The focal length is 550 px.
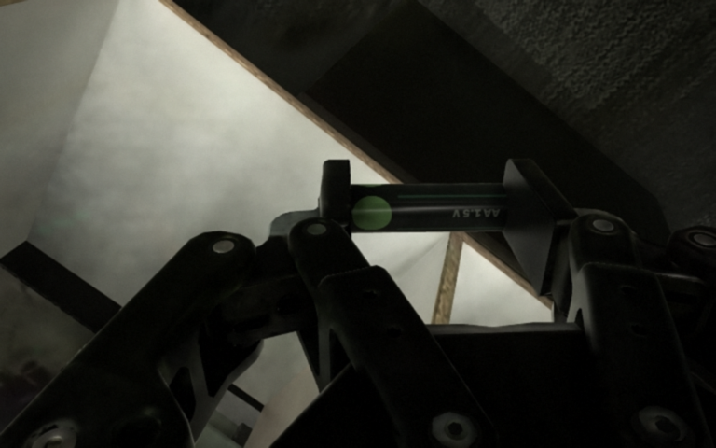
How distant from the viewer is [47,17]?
1.058 feet

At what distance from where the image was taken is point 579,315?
96 mm

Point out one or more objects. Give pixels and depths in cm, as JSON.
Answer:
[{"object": "battery", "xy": [422, 206], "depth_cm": 15.4}]

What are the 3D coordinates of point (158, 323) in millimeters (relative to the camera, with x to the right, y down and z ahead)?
(-32, 16, 87)

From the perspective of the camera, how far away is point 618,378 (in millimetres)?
72

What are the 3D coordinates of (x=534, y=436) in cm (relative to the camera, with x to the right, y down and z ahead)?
(2.3, 2.8, 7.2)

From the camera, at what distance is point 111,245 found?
508 millimetres

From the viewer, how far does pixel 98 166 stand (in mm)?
464

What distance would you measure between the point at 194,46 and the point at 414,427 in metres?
0.375

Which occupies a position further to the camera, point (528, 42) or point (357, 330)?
point (528, 42)

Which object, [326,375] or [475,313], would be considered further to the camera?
[475,313]

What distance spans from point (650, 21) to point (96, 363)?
84.0 centimetres

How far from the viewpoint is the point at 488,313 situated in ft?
1.448

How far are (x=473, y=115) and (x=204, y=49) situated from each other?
0.326 metres

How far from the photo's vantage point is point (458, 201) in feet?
0.507

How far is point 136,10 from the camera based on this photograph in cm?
38.4

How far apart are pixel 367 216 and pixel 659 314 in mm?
83

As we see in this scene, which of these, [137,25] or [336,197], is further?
[137,25]
